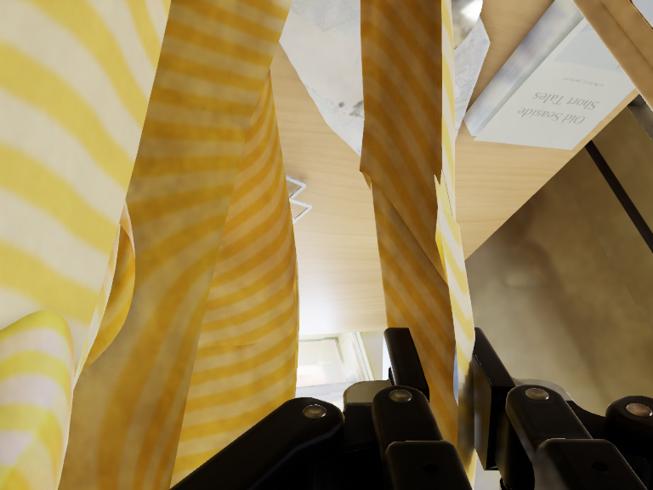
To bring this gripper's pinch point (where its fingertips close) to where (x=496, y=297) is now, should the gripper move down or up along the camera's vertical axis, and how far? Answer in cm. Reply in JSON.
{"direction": "down", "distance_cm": 6.8}

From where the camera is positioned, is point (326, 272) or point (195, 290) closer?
point (195, 290)

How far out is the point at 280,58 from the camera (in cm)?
42.3

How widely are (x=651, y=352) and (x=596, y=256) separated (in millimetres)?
241

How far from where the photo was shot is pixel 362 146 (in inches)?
7.49

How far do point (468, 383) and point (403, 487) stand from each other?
0.056 meters

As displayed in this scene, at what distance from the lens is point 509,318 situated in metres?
1.127

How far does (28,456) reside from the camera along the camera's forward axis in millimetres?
63

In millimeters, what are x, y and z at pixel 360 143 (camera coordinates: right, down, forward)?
(24, -73, 426)

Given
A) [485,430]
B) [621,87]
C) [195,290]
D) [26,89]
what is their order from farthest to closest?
[621,87]
[195,290]
[485,430]
[26,89]

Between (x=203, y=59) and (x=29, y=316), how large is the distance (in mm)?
125

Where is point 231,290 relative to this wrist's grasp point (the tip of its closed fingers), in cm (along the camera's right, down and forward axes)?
(-7.1, -1.3, 8.4)

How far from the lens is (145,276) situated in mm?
162

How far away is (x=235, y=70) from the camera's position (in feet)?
0.627

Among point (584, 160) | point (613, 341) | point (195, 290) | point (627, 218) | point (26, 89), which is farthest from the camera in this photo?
point (584, 160)

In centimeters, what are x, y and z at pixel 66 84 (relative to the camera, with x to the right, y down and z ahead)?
(-3.3, -2.1, 7.6)

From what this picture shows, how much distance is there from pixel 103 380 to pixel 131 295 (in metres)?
0.038

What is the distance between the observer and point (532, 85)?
474 millimetres

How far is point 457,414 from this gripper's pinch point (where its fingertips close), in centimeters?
1.8

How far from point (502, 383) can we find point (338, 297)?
2.110 ft

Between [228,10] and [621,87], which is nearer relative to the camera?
[228,10]

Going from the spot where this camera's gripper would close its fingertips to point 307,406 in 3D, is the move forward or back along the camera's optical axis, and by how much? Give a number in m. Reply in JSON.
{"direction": "back", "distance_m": 0.050}

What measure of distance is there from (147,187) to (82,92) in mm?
89

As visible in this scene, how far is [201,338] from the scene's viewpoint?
24.1 centimetres

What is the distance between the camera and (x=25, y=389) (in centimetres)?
6.8

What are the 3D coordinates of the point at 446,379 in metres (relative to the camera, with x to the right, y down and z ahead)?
(0.036, 0.040, 0.177)

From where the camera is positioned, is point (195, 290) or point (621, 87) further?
point (621, 87)
